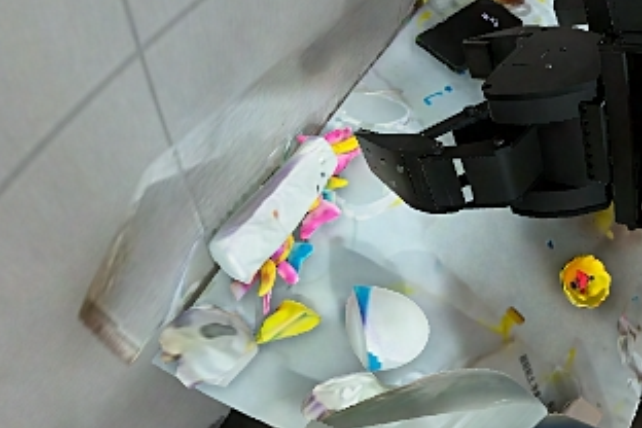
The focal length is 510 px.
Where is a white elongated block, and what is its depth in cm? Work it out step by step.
Location: (270, 212)
Edges: (222, 269), (329, 146)
Apparent size = √((329 − 222)² + (269 − 146)²) = 163 px
True size ≈ 15.6 cm
Distance from the camera = focal length × true size / apparent size = 510 × 15.6 / 163 = 48.8 cm
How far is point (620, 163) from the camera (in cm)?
20.2
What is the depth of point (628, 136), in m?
0.190
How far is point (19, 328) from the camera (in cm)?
25.0
